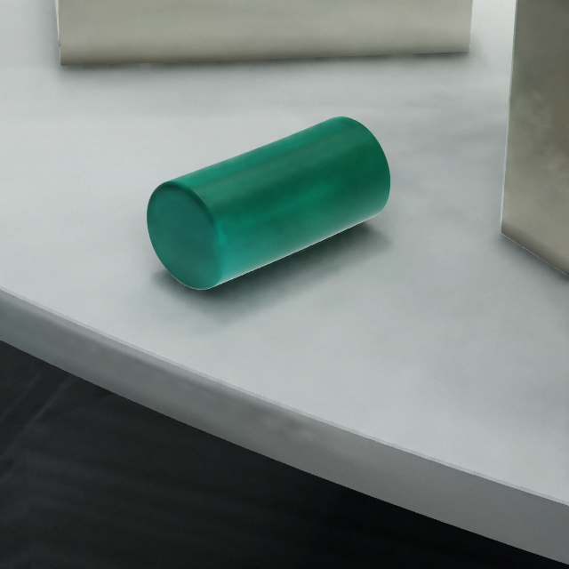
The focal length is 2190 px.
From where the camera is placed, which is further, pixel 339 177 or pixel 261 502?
pixel 261 502

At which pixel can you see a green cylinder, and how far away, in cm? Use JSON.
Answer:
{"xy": [315, 180], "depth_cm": 57.4}

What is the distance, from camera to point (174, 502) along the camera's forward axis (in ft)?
5.521

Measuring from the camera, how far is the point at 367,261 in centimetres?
58.5

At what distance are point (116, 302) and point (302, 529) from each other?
3.627 ft

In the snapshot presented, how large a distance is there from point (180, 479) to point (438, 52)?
1040 millimetres

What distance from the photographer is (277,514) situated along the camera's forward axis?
167.1 centimetres

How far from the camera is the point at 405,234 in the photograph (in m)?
0.598

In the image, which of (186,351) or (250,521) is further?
(250,521)

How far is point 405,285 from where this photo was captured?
0.573 m

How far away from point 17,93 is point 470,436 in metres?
0.227

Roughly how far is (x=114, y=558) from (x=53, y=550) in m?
0.046

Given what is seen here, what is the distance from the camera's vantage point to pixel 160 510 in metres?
1.673

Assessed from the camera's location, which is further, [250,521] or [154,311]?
[250,521]

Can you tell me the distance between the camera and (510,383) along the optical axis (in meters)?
0.532

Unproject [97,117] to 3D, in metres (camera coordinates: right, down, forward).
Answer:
(-0.056, -0.050, 0.661)

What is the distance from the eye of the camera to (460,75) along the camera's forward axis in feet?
2.265

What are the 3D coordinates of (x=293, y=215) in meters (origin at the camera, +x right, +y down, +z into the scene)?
(0.002, -0.018, 0.568)
